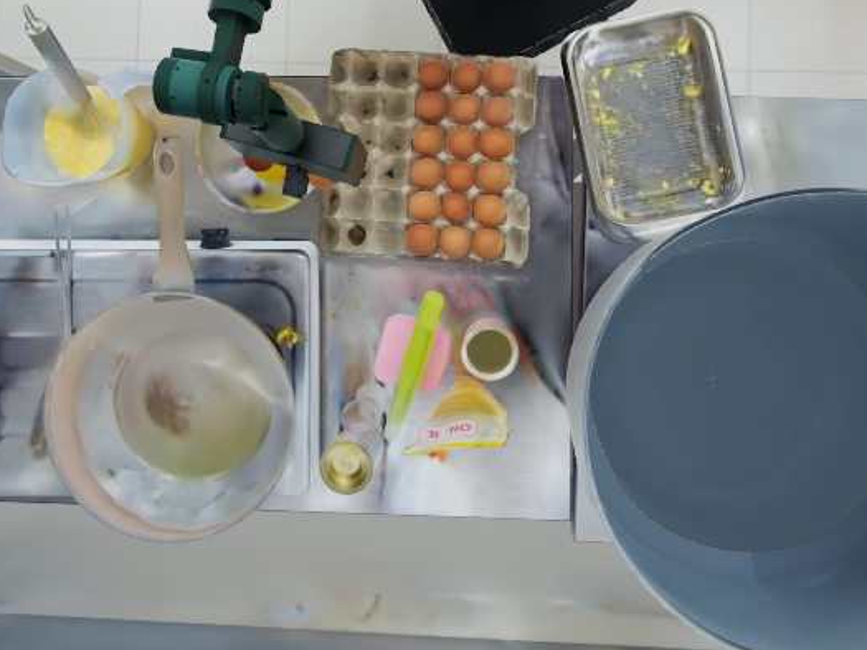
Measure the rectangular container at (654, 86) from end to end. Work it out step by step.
Physical size ≈ 29.3 cm
Endpoints: (635, 14), (678, 219)
Size in the image = √((678 - 635)² + (219 - 14)²) = 209 px
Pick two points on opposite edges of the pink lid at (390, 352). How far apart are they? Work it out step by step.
Physical size ≈ 9.6 cm
Endpoints: (382, 380), (403, 315)
Size in the image = √((403 - 382)² + (380 - 315)²) = 68 px
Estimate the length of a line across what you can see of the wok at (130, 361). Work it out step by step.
Physical size ≈ 25.9 cm
Endpoints: (42, 402), (240, 311)
Size in the image = √((240 - 42)² + (402 - 311)²) = 218 px
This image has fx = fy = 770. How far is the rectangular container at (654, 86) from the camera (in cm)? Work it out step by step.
Depth = focal length · physical size / size in the image = 770 · 29.3 / 209 = 107.9 cm
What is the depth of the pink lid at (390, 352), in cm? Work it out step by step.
Depth = focal length · physical size / size in the image = 770 · 9.6 / 68 = 108.7 cm
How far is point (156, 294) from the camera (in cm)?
93.6
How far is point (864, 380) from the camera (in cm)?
106.4
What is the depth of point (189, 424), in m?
1.014
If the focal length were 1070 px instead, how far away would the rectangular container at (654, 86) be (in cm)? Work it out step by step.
Depth = focal length · physical size / size in the image = 1070 · 29.3 / 209 = 150.0 cm
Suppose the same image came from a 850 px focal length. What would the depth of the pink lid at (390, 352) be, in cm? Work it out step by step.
Depth = focal length · physical size / size in the image = 850 · 9.6 / 68 = 120.0 cm
